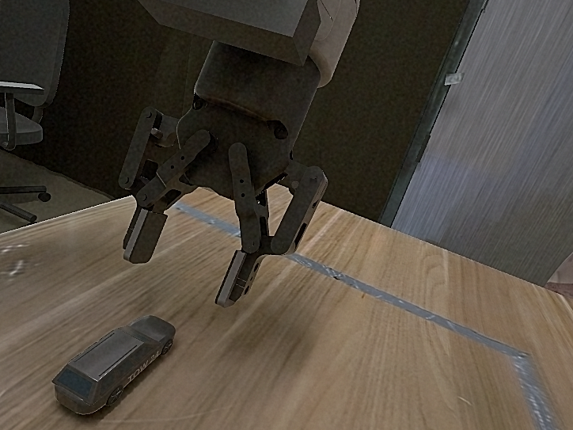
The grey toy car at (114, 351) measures 29 mm across.
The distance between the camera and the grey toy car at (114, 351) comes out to 198 mm.
